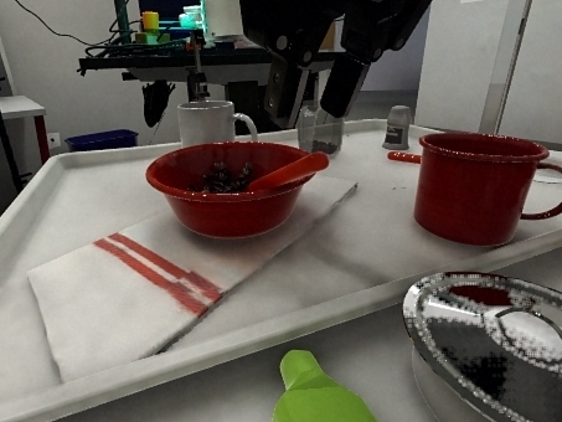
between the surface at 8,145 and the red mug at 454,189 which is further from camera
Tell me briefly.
Looks like the surface at 8,145.
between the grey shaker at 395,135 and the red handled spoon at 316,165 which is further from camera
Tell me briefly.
Looks like the grey shaker.
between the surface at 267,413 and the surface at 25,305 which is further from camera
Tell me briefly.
Looks like the surface at 25,305.
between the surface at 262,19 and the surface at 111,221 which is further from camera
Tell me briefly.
Looks like the surface at 111,221.
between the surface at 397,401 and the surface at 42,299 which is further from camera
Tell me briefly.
Looks like the surface at 42,299.
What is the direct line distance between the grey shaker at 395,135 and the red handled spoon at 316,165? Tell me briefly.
Around 40.5 cm.
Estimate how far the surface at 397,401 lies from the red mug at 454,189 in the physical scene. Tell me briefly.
roughly 17.3 cm
